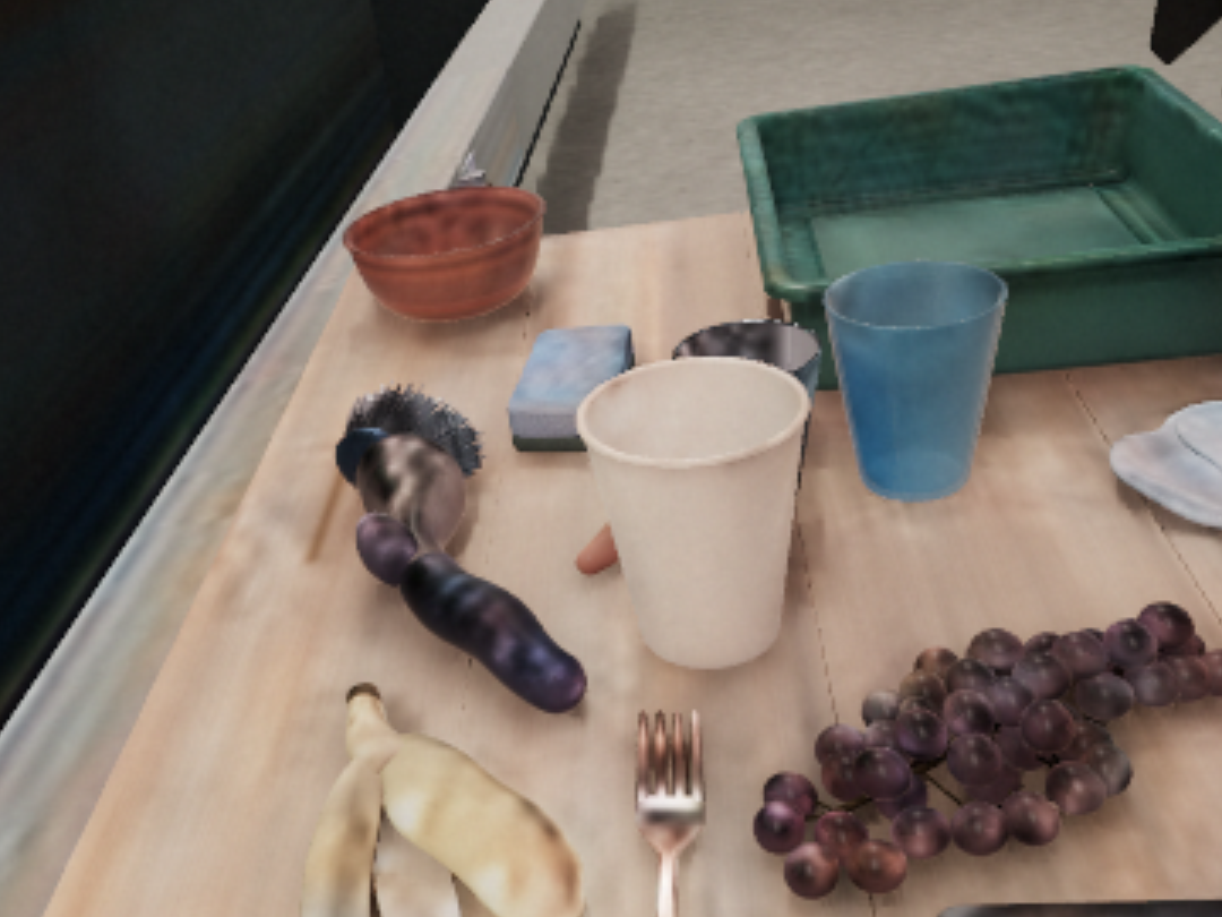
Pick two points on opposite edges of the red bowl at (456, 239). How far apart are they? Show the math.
Physical span ~ 12.7 cm
Edge pixels: (350, 254), (539, 254)
Span in pixels = 539 - 350 = 189 px
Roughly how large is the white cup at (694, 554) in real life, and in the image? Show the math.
Physical span ~ 13.1 cm
Edge pixels: (694, 357), (694, 669)
Span in pixels = 669 - 357 = 312 px
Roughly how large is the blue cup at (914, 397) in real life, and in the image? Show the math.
Physical span ~ 11.5 cm
Edge pixels: (914, 262), (914, 501)
Span in pixels = 501 - 262 = 239 px
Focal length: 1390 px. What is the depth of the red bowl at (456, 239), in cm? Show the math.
Distance = focal length * physical span / span in pixels = 1390 * 12.7 / 189 = 93.4 cm
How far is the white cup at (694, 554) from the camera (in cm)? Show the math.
Distance = focal length * physical span / span in pixels = 1390 * 13.1 / 312 = 58.4 cm
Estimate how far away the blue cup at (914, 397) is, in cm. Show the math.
Distance = focal length * physical span / span in pixels = 1390 * 11.5 / 239 = 66.9 cm
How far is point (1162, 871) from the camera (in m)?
0.452
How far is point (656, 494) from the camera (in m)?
0.530
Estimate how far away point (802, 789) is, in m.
0.490
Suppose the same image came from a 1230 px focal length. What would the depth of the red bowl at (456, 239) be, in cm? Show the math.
Distance = focal length * physical span / span in pixels = 1230 * 12.7 / 189 = 82.7 cm
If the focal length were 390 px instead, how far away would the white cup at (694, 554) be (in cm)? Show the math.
Distance = focal length * physical span / span in pixels = 390 * 13.1 / 312 = 16.4 cm
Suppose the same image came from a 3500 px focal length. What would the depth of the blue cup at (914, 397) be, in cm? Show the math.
Distance = focal length * physical span / span in pixels = 3500 * 11.5 / 239 = 168.4 cm
